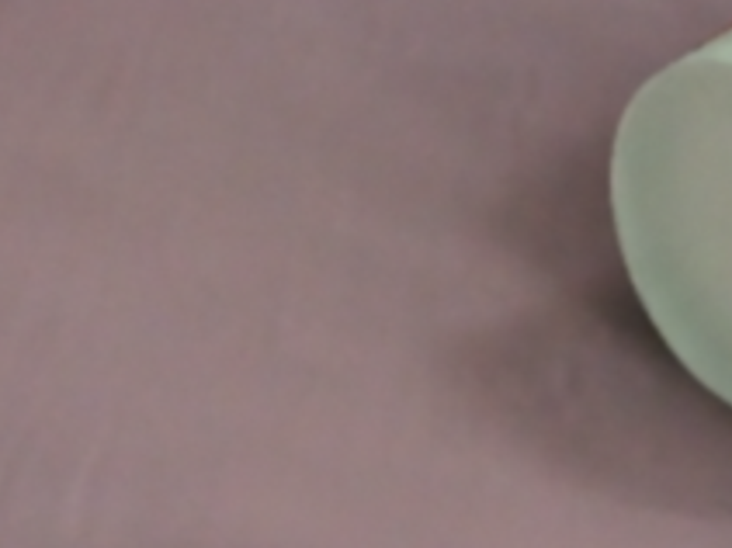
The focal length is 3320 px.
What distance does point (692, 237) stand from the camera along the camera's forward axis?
0.474m

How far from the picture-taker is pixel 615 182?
18.64 inches

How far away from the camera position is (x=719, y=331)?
0.476 metres

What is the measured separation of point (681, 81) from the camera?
0.464 metres

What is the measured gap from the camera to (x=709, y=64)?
1.474 ft

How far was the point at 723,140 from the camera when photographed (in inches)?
18.16
